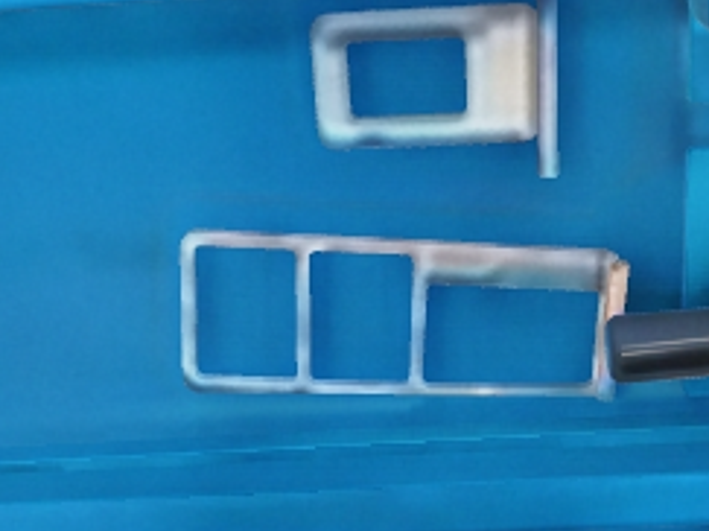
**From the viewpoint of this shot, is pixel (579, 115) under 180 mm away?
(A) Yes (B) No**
A

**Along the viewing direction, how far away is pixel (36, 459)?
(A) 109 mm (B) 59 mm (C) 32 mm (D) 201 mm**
A

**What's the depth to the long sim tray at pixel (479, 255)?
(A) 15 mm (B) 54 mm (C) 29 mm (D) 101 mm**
D

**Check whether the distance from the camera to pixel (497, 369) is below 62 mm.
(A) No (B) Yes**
A

